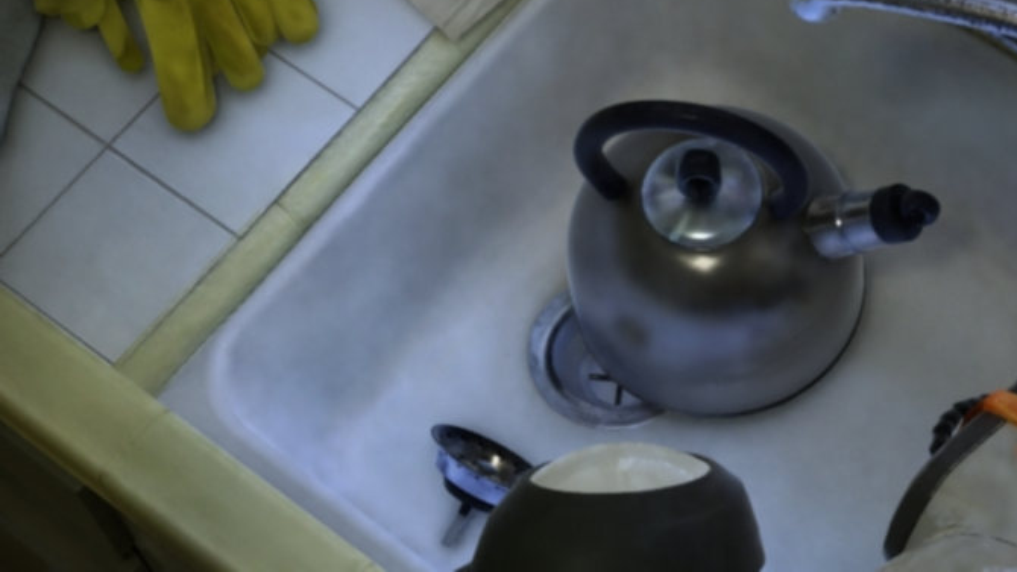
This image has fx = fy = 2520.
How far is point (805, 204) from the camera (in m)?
1.51
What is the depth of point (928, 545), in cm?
100.2
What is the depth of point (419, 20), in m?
1.56
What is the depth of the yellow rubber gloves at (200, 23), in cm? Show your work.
True size ≈ 15.6 cm
Endpoints: (66, 23), (318, 23)
Size in the image = 318 − 66 = 252 px
Depth = focal length × true size / size in the image = 2520 × 15.6 / 252 = 156.0 cm
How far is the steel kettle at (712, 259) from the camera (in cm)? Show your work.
True size ≈ 18.6 cm
Endpoints: (566, 259), (863, 259)
Size in the image = 863 − 566 = 297 px
Depth = focal length × true size / size in the image = 2520 × 18.6 / 297 = 157.8 cm
